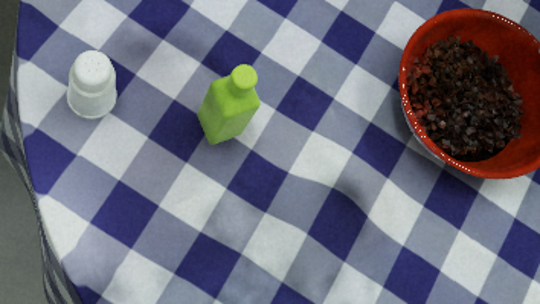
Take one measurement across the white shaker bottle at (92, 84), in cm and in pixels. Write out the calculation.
Actual size ≈ 3.8 cm
Edge pixels: (69, 84), (115, 84)
Size in the image = 115 − 69 = 46 px
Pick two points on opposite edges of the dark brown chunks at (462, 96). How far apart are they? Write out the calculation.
Actual size ≈ 12.2 cm
Edge pixels: (430, 44), (498, 153)
Size in the image = √((498 − 430)² + (153 − 44)²) = 128 px
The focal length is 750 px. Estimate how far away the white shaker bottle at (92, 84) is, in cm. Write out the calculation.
Depth = focal length × actual size ÷ size in the image = 750 × 3.8 ÷ 46 = 62.0 cm
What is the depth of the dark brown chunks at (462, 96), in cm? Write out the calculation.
Depth = focal length × actual size ÷ size in the image = 750 × 12.2 ÷ 128 = 71.5 cm
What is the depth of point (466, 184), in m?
0.705
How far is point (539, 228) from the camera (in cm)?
70.4
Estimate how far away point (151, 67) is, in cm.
68.3
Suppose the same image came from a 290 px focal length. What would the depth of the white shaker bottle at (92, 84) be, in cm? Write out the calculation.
Depth = focal length × actual size ÷ size in the image = 290 × 3.8 ÷ 46 = 24.0 cm
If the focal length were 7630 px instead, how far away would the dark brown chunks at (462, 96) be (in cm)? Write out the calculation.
Depth = focal length × actual size ÷ size in the image = 7630 × 12.2 ÷ 128 = 727.2 cm
